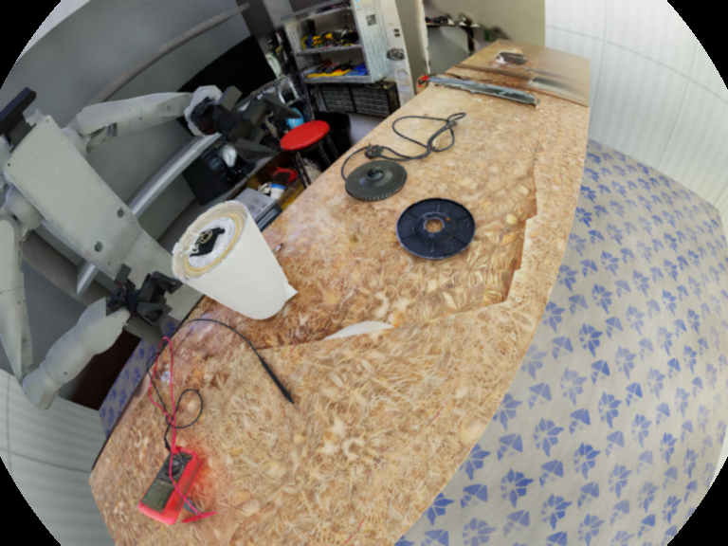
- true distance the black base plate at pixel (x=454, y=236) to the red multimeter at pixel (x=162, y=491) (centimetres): 73.8
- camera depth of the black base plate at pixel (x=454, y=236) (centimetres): 52.7
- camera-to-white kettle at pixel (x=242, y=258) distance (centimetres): 39.0
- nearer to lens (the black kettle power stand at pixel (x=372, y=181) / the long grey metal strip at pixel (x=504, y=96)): black kettle power stand
